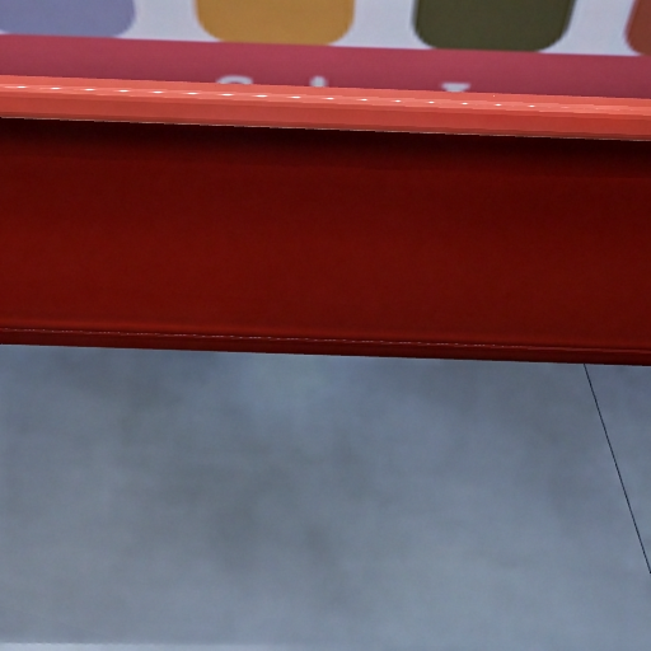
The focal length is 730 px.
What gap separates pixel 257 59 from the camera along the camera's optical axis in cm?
12.0

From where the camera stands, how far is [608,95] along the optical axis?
12.5 centimetres

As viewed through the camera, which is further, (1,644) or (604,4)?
(1,644)

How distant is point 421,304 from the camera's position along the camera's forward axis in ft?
0.412

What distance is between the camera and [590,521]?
0.452 metres

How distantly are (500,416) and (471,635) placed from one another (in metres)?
0.160

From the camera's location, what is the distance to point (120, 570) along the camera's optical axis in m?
0.419

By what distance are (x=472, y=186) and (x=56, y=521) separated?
403mm

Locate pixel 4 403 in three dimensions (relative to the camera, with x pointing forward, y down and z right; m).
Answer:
(0.502, 0.054, -0.222)

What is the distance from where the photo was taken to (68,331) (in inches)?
5.17

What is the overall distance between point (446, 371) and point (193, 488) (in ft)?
0.665

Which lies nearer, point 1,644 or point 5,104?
point 5,104

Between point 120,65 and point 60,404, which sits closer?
point 120,65

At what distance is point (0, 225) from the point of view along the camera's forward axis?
0.116 m

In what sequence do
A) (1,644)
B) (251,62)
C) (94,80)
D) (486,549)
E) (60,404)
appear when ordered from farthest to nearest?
(60,404), (486,549), (1,644), (251,62), (94,80)

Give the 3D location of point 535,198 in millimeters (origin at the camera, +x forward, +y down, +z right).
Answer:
(110, -19, 32)

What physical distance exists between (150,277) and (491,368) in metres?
0.450

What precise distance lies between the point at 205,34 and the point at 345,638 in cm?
35.4

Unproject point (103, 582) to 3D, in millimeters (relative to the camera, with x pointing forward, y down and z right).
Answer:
(413, 146, -126)

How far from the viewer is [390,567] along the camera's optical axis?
0.426 metres

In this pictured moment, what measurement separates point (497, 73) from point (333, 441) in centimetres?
38.7

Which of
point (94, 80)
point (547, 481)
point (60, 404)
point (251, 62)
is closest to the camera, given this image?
point (94, 80)

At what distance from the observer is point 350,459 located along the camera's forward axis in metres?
0.479
